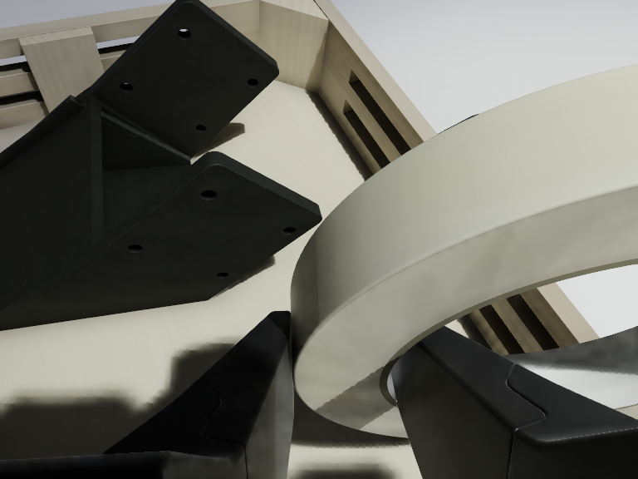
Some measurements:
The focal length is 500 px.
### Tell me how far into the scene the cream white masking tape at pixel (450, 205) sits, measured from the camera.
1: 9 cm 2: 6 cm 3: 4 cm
2: 6 cm

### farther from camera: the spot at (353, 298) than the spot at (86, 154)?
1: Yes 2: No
2: No

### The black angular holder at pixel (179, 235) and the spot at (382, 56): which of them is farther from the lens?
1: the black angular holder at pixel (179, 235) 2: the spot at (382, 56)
2: the spot at (382, 56)

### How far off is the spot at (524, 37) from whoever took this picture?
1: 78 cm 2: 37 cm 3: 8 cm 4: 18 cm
2: 37 cm

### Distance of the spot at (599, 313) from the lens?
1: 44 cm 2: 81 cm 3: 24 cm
3: 24 cm

